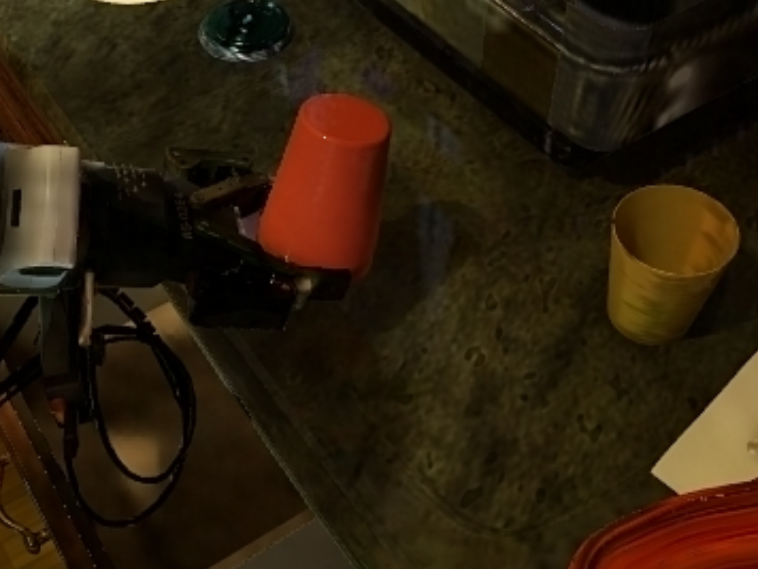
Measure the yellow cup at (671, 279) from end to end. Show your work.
Physical span ≈ 10.3 cm
Opposite edges: (668, 342), (677, 185)
Span in pixels = √((677 - 668)² + (342 - 185)²) = 157 px
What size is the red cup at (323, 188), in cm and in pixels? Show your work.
Physical span ≈ 10.4 cm
Opposite edges: (314, 265), (336, 94)
Span in pixels = √((336 - 314)² + (265 - 94)²) = 172 px
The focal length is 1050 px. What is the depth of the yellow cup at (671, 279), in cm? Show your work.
Depth = focal length × physical span / span in pixels = 1050 × 10.3 / 157 = 68.9 cm
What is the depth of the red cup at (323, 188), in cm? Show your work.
Depth = focal length × physical span / span in pixels = 1050 × 10.4 / 172 = 63.5 cm
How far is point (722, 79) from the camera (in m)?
0.757
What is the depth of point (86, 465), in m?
0.858
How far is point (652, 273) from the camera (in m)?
0.631
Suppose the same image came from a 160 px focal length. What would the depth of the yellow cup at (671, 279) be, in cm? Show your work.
Depth = focal length × physical span / span in pixels = 160 × 10.3 / 157 = 10.5 cm
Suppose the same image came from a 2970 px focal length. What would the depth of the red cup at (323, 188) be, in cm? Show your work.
Depth = focal length × physical span / span in pixels = 2970 × 10.4 / 172 = 179.6 cm
